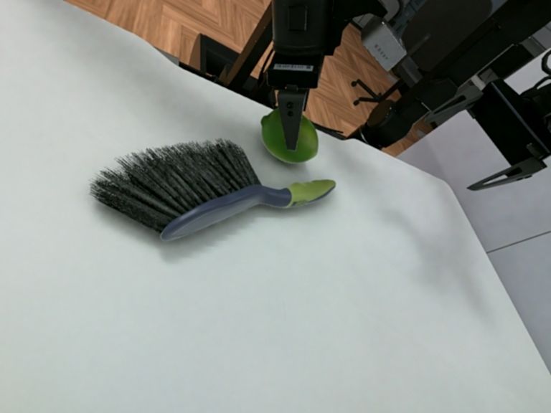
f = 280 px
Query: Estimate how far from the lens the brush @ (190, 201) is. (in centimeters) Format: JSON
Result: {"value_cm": 22.5}
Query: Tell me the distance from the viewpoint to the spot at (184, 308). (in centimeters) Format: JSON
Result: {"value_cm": 22.3}
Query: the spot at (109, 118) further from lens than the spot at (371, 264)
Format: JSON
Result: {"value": false}
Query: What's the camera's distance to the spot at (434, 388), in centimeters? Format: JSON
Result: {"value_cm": 33.9}
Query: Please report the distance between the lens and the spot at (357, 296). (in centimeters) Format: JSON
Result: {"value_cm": 34.2}
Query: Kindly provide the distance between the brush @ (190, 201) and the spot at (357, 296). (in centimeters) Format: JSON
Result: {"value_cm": 23.8}
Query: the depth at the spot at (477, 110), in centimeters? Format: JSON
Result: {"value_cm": 36.2}
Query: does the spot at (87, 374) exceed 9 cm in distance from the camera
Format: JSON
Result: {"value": true}
